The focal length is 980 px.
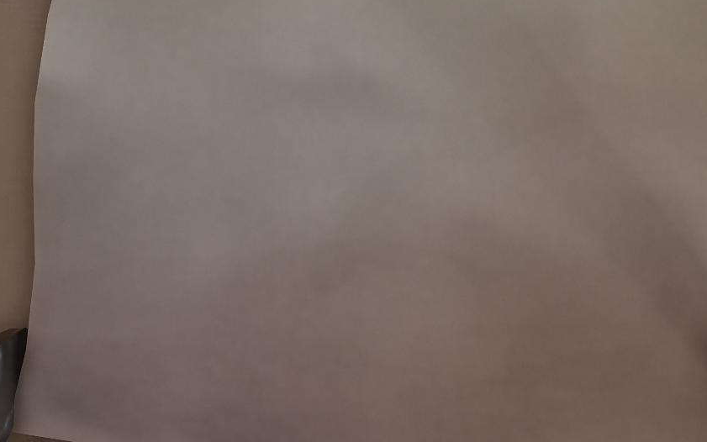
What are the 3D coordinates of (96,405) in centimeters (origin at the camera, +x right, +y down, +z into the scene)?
(-3.1, 2.2, 12.1)

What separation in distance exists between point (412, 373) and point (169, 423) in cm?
3.0

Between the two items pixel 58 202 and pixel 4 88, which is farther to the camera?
pixel 4 88

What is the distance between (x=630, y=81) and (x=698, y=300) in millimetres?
29

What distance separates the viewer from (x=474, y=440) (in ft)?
0.397

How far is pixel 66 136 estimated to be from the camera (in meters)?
0.123

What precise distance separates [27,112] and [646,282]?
0.316 ft

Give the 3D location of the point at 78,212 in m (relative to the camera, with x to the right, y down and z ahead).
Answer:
(-0.034, -0.001, 0.123)

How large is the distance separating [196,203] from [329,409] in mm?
30

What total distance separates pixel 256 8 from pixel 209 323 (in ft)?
0.131

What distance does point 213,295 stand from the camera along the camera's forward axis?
0.399 feet

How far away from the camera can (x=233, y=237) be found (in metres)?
0.122

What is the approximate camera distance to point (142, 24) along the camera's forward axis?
0.124 metres

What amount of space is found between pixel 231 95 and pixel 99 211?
0.022m

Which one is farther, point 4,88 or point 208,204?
point 4,88

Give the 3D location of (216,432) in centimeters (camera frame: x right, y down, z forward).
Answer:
(-1.7, 2.6, 12.1)

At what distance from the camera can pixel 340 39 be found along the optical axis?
12.4 centimetres

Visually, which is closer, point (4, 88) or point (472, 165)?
point (472, 165)

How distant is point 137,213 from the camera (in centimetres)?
12.3

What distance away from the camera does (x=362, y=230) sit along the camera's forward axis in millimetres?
123

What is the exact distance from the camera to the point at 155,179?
0.123 meters
